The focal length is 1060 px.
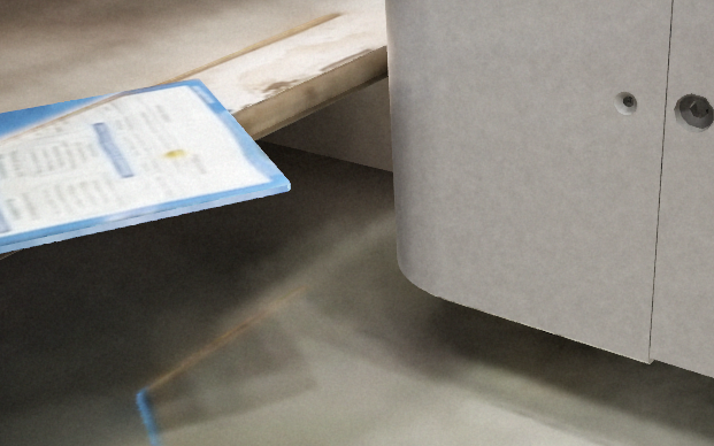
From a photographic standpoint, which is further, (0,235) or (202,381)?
(202,381)

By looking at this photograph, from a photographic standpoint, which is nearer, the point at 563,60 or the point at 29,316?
the point at 563,60

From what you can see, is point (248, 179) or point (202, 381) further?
point (202, 381)

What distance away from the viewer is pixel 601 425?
494 millimetres

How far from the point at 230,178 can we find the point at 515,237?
0.413 feet

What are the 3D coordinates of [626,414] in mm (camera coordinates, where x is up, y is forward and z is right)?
(-89, 501, 126)

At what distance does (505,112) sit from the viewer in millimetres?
440

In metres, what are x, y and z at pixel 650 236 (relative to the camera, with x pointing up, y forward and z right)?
(-0.005, 0.421, 0.115)

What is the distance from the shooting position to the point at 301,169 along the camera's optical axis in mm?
790

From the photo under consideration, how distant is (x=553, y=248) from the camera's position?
451 millimetres

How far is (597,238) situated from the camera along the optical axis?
43.6cm

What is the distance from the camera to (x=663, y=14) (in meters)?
0.38

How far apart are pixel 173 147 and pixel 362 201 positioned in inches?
10.93

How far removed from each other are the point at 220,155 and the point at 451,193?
104mm

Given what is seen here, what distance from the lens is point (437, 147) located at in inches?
18.46

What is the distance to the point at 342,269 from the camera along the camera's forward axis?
0.65 m

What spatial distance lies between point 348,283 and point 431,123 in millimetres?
186
